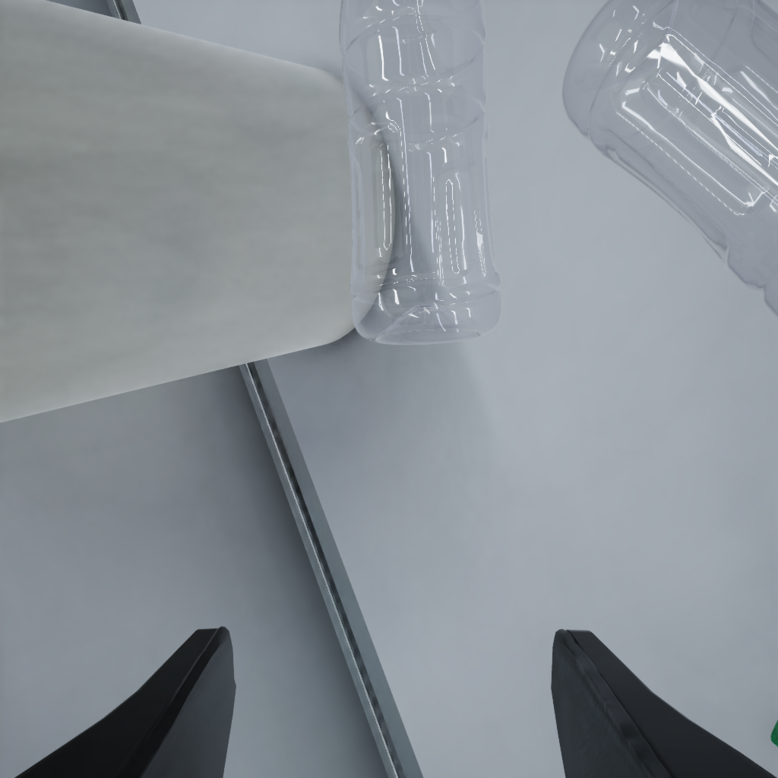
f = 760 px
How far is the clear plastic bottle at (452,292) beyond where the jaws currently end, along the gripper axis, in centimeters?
That'd be 16.6 centimeters.
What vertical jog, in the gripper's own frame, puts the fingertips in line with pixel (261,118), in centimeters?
In the gripper frame, the vertical correction needed to align with pixel (261,118) is 15.5 centimeters up.
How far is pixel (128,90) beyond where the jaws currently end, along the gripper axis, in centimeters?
That'd be 17.1 centimeters.
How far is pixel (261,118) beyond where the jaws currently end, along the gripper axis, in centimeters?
That'd be 21.6 centimeters.
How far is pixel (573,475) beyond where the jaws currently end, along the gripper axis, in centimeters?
That'd be 20.9 centimeters.
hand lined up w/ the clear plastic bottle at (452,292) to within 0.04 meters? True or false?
false
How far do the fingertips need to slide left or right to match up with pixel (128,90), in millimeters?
Roughly 101 millimeters to the left for pixel (128,90).
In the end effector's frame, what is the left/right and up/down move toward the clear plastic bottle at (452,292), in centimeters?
Move 2.3 centimeters to the right and 7.8 centimeters up.
